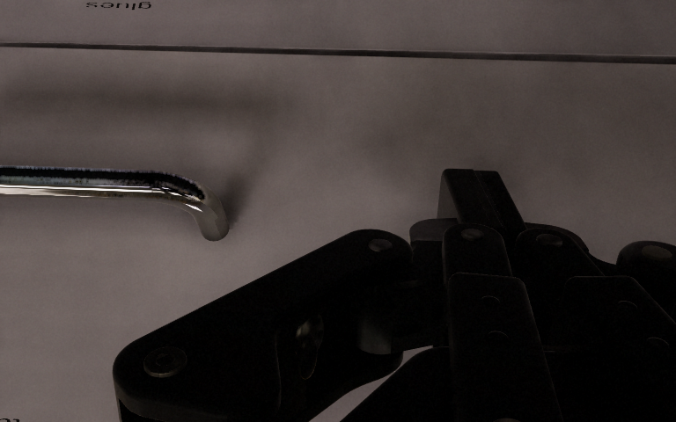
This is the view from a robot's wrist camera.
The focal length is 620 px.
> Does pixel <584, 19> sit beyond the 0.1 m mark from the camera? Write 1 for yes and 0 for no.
1
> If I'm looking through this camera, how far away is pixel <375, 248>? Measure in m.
0.114
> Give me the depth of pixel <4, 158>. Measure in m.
0.196
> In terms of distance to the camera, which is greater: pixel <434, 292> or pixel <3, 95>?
pixel <3, 95>
